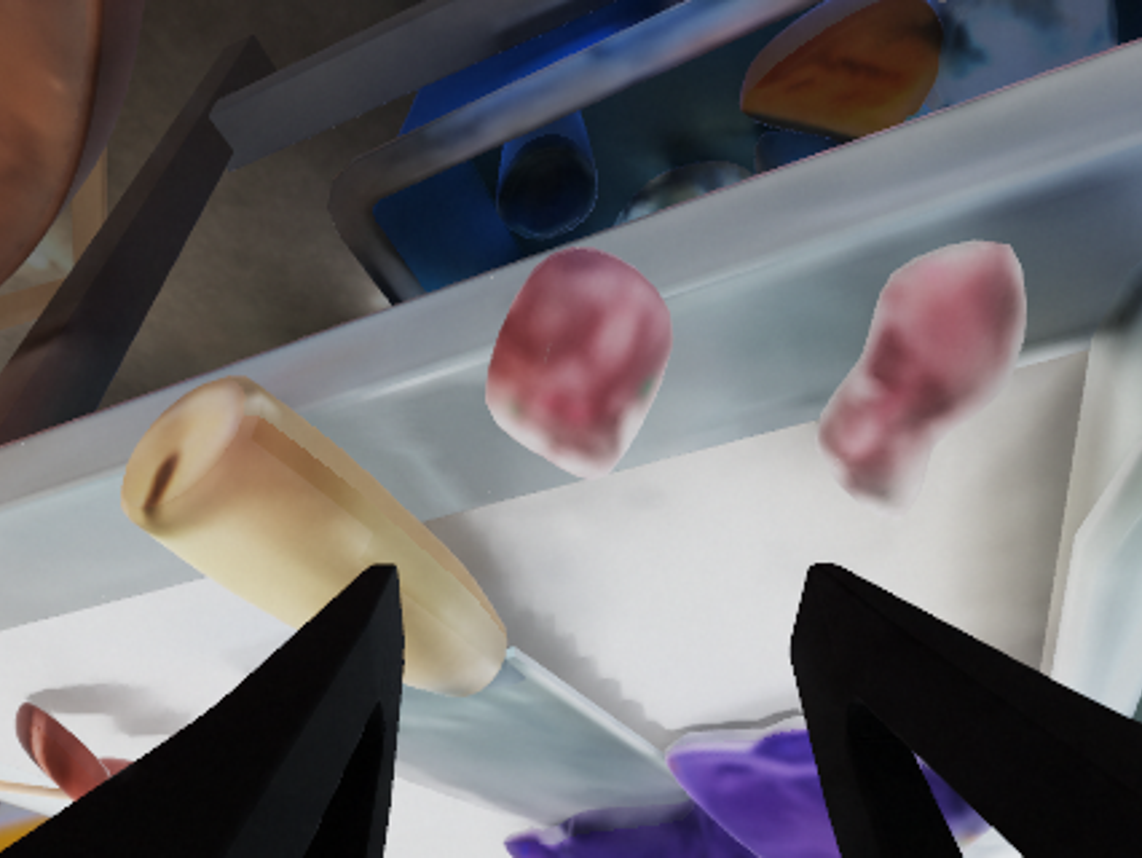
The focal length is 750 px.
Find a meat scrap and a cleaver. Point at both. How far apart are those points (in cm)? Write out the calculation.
Meat scrap: at (609, 333), depth ≈ 11.4 cm
Cleaver: at (213, 467), depth ≈ 11.5 cm
Offset in the image plane ≈ 6.4 cm
Depth offset = 11.5 − 11.4 = 0.1 cm
Distance = √(offset in the image plane² + depth offset²) = √(6.4² + 0.1²) = 6.4 cm
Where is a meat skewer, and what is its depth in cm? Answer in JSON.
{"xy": [62, 749], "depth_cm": 22.4}
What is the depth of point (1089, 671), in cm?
11.4
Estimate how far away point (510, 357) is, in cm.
12.0
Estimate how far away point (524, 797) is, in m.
0.30
